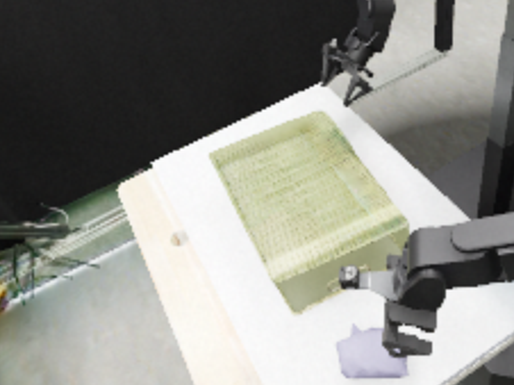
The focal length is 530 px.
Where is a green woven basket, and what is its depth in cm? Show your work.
Position in the image: (312, 217)
Endpoints: (249, 236), (371, 173)
Span in the image = sqrt((371 - 249)^2 + (236 - 173)^2) = 137 px
True span: about 26.7 cm
Distance from the camera = focal length * true span / span in the image = 530 * 26.7 / 137 = 103.3 cm
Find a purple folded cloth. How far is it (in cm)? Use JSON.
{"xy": [371, 358], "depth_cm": 82.8}
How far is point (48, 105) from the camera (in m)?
1.82
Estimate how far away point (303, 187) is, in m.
1.02
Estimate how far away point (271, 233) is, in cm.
95.1
